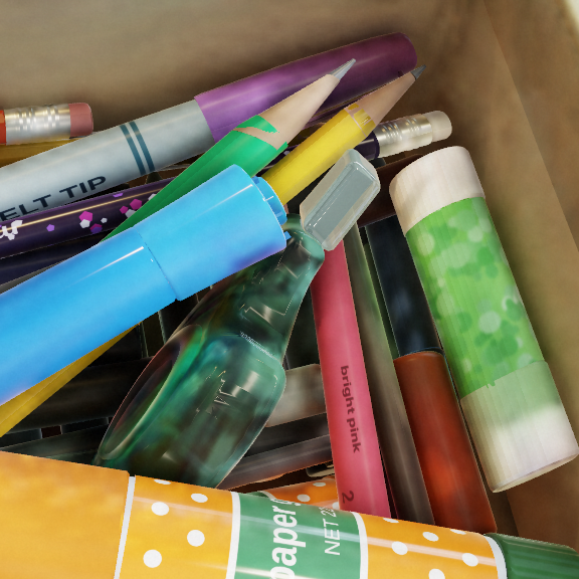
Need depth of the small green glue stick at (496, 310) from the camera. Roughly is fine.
Roughly 8 inches
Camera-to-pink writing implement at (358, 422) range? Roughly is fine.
Roughly 8 inches
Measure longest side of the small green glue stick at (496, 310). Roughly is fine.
Roughly 2 inches
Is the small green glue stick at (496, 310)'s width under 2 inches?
Yes
